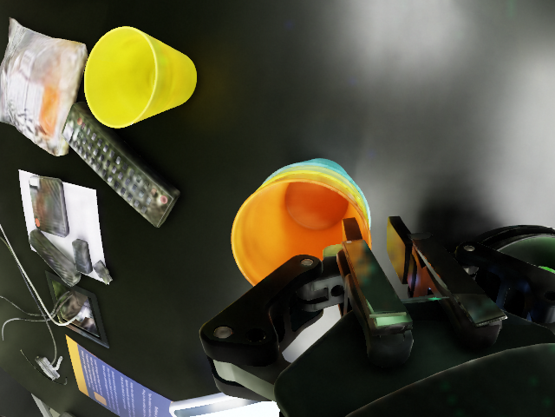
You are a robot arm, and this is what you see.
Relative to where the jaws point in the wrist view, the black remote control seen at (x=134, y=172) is 0.8 centimeters up.
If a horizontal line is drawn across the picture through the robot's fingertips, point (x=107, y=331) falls below it.
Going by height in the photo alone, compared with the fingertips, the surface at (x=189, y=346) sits lower.
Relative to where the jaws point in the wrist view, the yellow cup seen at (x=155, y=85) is 8.8 centimeters up.
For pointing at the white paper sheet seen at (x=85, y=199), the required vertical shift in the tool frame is down.
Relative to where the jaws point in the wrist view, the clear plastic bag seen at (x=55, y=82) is 11.3 centimeters up.
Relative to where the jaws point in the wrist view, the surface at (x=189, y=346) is 23.3 centimeters down.
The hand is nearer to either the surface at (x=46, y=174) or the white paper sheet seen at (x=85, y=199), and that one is the white paper sheet seen at (x=85, y=199).
